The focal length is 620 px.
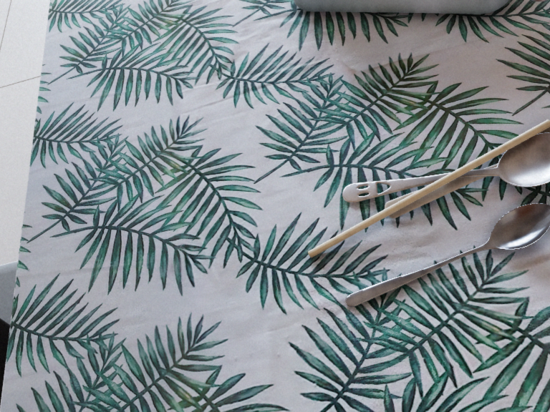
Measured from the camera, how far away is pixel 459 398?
1.302 feet

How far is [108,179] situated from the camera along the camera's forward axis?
22.60 inches

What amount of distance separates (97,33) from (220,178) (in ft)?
0.954

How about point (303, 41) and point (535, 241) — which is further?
point (303, 41)

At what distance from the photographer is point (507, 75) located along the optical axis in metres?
0.534

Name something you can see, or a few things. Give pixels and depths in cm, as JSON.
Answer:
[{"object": "steel spoon", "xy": [513, 230], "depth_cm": 44.9}]

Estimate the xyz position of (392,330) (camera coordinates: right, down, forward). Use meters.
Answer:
(0.081, 0.086, 0.432)

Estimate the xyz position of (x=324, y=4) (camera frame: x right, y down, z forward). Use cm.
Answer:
(5.0, -20.3, 62.2)

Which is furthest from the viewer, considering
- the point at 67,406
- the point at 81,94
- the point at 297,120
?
the point at 81,94

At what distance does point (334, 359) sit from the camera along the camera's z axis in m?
0.429

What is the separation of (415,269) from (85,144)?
1.139 ft

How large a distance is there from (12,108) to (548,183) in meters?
1.392

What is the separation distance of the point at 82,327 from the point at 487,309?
0.307 m

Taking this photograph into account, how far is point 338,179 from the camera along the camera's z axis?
0.513 meters

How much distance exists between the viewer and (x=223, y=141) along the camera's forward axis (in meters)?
0.566

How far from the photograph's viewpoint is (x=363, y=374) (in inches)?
16.48

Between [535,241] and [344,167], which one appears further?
[344,167]

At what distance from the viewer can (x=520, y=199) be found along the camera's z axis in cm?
46.6
